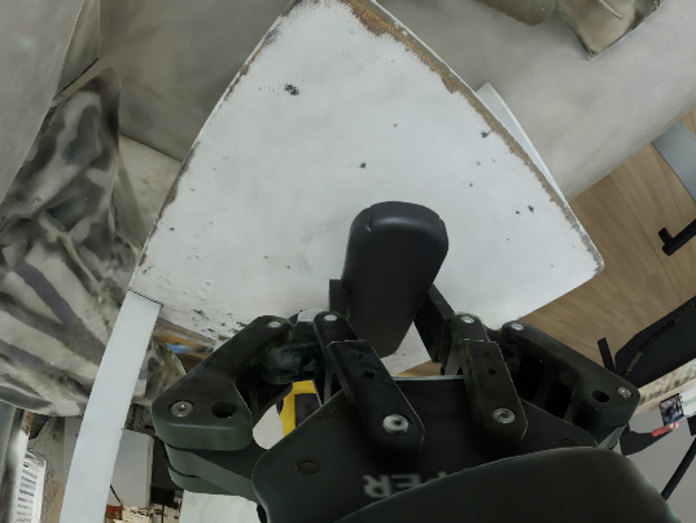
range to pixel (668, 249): 1.137 metres
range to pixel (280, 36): 0.122 metres
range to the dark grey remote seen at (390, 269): 0.143 metres
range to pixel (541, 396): 0.109 metres
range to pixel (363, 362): 0.091 metres
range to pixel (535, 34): 0.347 metres
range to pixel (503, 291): 0.249 metres
